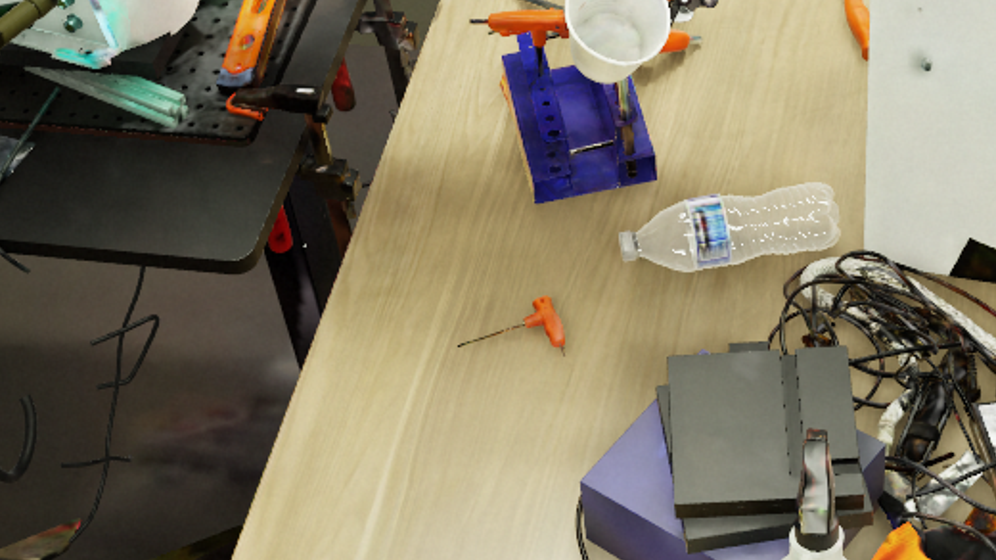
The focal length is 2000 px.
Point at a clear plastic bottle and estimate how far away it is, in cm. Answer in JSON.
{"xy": [786, 211], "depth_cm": 183.3}
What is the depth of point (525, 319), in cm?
185.3
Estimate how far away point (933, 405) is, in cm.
171.4
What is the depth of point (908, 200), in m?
1.78
